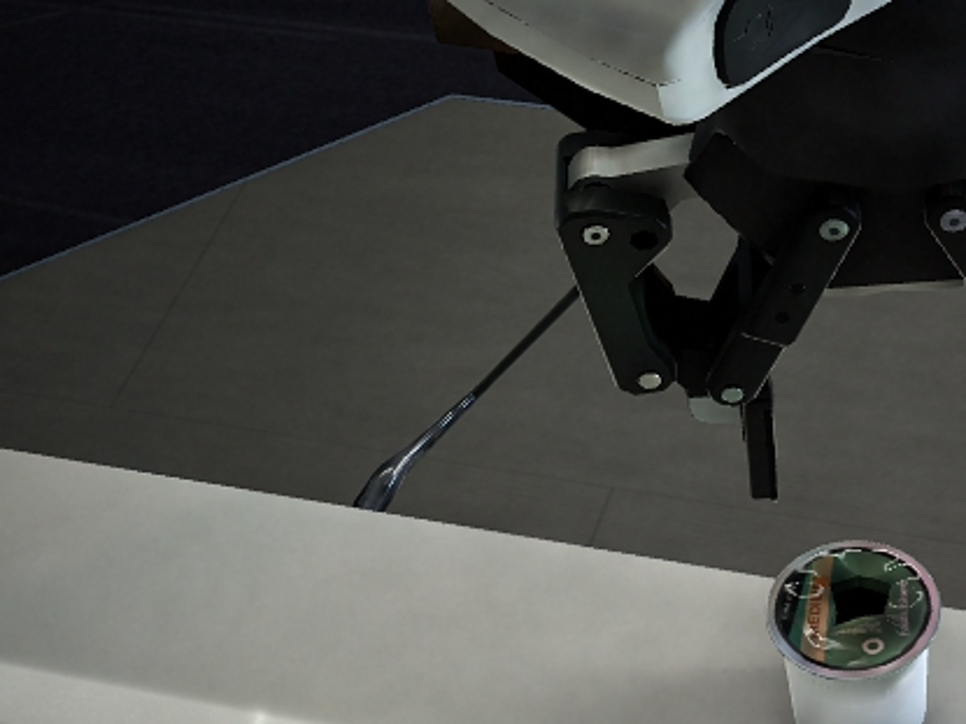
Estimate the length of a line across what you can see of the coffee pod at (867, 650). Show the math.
Real size: about 3.8 cm
Endpoints: (780, 650), (925, 650)
Size in the image = 925 - 780 = 145 px
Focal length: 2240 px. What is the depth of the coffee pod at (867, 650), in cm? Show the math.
Distance = focal length * real size / size in the image = 2240 * 3.8 / 145 = 58.7 cm
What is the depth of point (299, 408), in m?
1.92
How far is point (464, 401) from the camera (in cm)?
172.8
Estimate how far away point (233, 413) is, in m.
1.93
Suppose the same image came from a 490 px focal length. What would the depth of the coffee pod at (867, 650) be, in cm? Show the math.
Distance = focal length * real size / size in the image = 490 * 3.8 / 145 = 12.8 cm
